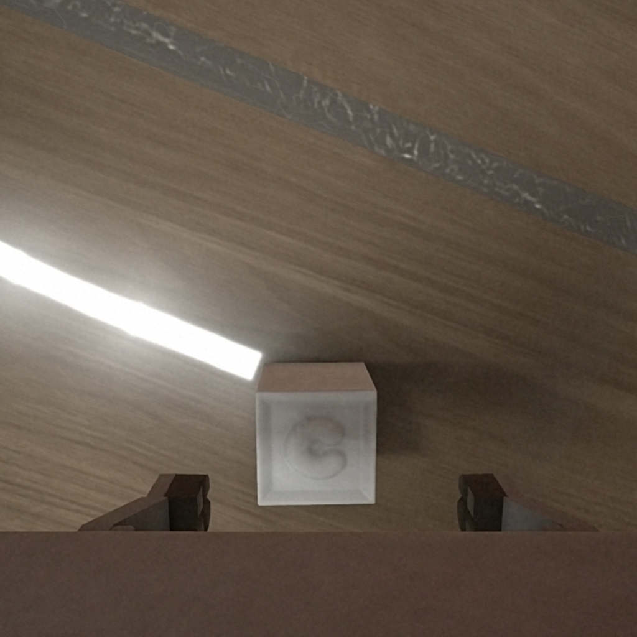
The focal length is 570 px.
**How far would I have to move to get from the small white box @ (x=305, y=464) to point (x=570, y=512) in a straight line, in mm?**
approx. 161 mm

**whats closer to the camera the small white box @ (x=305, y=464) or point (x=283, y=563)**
point (x=283, y=563)

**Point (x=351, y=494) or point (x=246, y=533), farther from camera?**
point (x=351, y=494)

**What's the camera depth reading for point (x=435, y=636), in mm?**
approx. 95 mm

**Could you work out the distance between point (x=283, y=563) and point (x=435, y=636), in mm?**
approx. 33 mm

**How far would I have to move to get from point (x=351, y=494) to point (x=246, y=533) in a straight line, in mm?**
approx. 125 mm

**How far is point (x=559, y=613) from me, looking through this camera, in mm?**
approx. 100 mm

